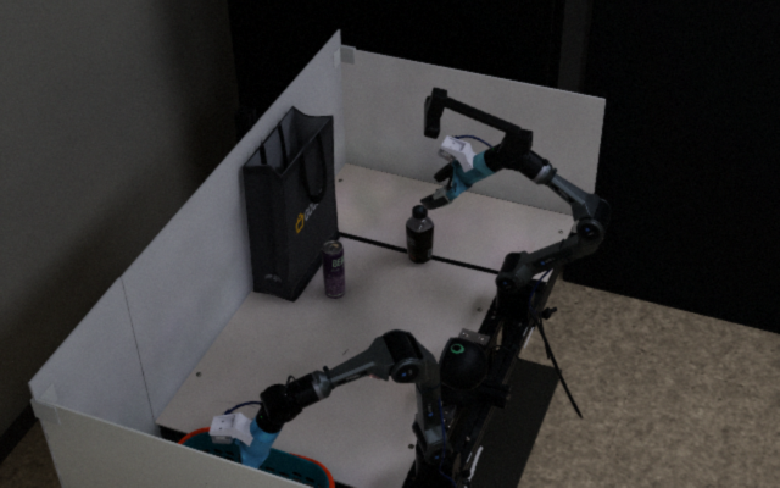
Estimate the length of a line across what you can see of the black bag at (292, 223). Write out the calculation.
Real span ≈ 47.4 cm
Endpoints: (286, 114), (297, 298)
Apparent span = √((297 - 286)² + (298 - 114)²) = 184 px
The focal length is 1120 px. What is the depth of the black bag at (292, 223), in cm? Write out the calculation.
Depth = focal length × real span / apparent span = 1120 × 47.4 / 184 = 288.5 cm
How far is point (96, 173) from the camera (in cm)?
366.1
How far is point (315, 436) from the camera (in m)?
2.546
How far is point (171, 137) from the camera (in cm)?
405.6
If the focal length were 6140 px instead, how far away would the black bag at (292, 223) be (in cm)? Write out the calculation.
Depth = focal length × real span / apparent span = 6140 × 47.4 / 184 = 1581.7 cm
